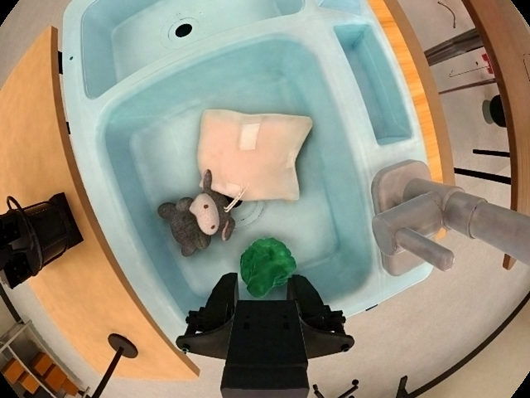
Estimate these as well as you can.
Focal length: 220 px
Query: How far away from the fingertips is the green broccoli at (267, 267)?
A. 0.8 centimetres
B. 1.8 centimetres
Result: B. 1.8 centimetres
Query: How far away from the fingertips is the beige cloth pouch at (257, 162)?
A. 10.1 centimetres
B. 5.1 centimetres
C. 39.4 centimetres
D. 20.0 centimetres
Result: A. 10.1 centimetres
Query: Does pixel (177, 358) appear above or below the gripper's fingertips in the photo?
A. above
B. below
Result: B. below
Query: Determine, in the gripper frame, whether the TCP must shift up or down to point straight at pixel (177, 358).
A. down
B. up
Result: A. down
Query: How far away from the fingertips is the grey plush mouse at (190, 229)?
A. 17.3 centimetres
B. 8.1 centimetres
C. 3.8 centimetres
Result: B. 8.1 centimetres
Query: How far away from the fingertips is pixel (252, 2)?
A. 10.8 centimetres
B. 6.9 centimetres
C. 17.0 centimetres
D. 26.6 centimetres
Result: D. 26.6 centimetres
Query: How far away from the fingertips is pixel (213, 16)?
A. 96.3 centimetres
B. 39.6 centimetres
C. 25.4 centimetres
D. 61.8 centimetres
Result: C. 25.4 centimetres
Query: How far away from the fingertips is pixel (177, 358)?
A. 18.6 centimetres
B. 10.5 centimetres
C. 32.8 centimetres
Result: C. 32.8 centimetres
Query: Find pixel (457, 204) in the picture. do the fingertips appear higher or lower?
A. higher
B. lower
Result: B. lower
